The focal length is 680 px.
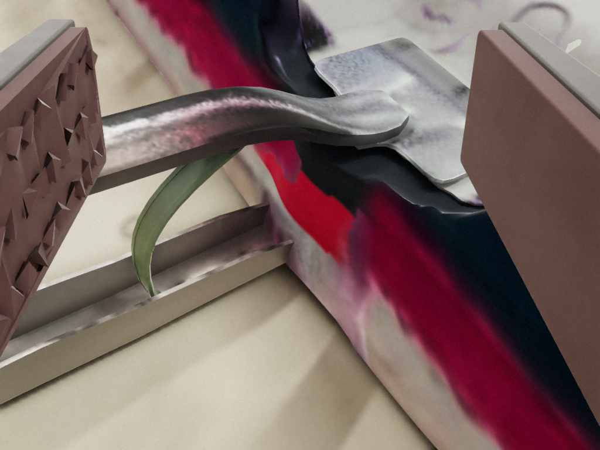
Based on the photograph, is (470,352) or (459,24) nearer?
(470,352)

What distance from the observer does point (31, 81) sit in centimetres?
6.9

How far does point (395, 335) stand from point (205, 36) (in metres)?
0.109

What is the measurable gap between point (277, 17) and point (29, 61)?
4.73 inches

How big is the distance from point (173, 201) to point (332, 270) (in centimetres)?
4.8

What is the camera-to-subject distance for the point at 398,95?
0.590 feet

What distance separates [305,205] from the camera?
0.172 m

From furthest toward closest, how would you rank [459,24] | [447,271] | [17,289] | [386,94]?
[459,24] → [386,94] → [447,271] → [17,289]

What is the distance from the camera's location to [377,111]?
0.168m

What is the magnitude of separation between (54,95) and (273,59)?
0.369 ft

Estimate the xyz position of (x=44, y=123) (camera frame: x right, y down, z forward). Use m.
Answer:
(-0.027, -0.011, 0.071)

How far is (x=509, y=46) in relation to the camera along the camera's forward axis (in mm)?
82

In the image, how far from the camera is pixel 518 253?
7.4cm

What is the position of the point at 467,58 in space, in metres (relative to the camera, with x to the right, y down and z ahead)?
(0.049, -0.048, 0.197)

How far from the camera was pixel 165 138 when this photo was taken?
0.416 ft

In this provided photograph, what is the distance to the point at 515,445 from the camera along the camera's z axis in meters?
0.135

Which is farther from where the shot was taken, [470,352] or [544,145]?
[470,352]
